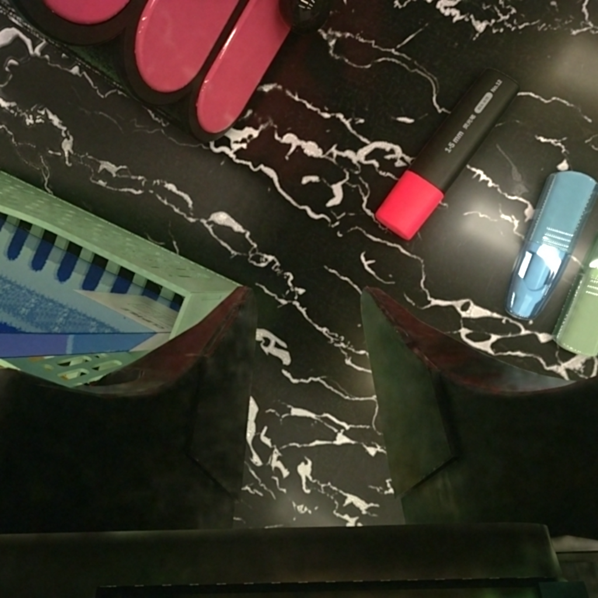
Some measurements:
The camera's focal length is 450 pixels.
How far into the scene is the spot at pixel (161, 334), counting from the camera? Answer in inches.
Maybe 8.7 in.
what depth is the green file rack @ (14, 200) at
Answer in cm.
26.5 cm.
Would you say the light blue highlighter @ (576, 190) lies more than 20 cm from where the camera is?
Yes.
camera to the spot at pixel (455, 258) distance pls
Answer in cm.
It's roughly 27.4 cm from the lens.
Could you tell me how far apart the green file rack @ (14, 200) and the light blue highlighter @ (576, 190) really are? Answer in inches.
roughly 12.7 in
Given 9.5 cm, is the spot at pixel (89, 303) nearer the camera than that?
No.
